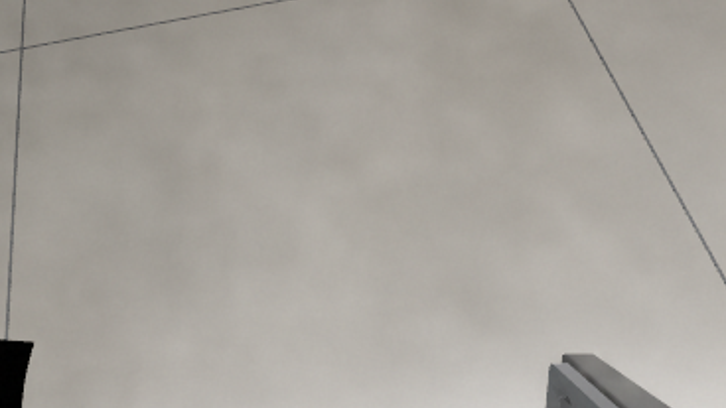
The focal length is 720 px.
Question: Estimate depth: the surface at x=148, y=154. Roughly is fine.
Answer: 93 centimeters.

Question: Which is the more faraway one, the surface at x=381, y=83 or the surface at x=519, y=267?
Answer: The surface at x=381, y=83.

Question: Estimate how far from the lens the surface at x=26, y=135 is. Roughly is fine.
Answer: 95 centimeters.

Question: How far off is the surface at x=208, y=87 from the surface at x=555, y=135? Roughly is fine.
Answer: 46 centimeters.

